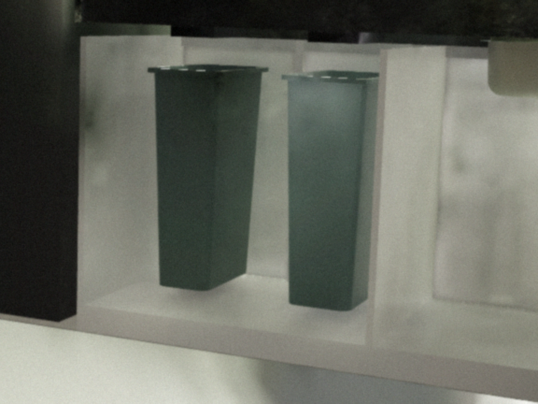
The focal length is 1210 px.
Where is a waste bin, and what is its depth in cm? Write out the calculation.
Location: (211, 187)
Endpoints: (208, 64), (208, 290)
Apparent span = 290 - 64 = 226 px
Actual span: about 62.2 cm
Depth = focal length * actual span / apparent span = 1210 * 62.2 / 226 = 333.0 cm
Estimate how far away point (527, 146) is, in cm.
330.0
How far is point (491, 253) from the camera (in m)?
3.379
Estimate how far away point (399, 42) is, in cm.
340.7
